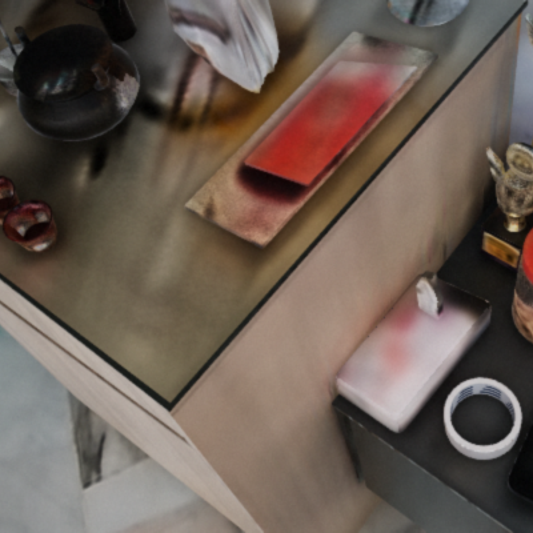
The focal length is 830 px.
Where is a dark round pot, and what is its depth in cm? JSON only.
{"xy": [52, 101], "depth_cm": 85.9}
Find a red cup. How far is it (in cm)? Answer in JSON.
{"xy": [36, 237], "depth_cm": 79.8}
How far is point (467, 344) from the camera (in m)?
1.047
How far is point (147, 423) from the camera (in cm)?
103.2
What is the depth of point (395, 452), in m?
1.055
